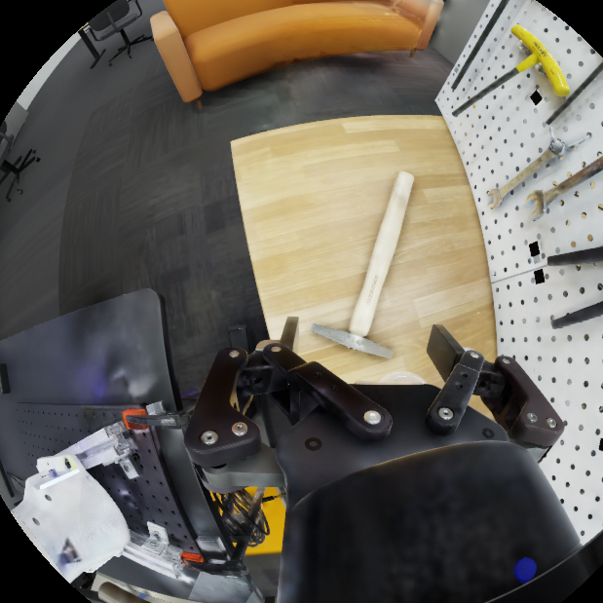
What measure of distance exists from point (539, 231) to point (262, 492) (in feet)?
2.182

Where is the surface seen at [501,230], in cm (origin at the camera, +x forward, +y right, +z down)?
(28.5, 28.6, -10.8)

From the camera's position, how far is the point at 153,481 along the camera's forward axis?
0.853 ft

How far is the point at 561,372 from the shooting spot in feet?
0.580

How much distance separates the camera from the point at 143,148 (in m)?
1.261

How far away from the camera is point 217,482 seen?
64mm

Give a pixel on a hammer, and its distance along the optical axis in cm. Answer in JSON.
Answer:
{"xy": [380, 265], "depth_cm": 31.4}

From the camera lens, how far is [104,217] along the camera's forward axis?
1.202 meters

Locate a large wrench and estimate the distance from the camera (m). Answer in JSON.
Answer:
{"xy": [543, 201], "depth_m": 0.173}

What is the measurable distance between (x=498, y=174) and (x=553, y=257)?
0.568 feet

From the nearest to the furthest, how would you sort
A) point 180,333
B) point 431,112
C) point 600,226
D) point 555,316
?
point 600,226 → point 555,316 → point 180,333 → point 431,112

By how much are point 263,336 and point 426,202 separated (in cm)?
85.5

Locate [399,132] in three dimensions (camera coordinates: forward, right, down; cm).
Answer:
(36.6, 16.5, -30.1)

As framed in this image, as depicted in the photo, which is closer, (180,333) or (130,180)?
(180,333)

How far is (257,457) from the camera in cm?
7.0

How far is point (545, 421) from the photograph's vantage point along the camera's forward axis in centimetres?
5.9

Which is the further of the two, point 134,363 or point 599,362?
point 134,363

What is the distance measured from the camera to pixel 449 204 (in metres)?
0.343

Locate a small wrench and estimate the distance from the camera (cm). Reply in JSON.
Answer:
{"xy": [535, 166], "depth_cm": 18.3}

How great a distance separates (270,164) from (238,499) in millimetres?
631
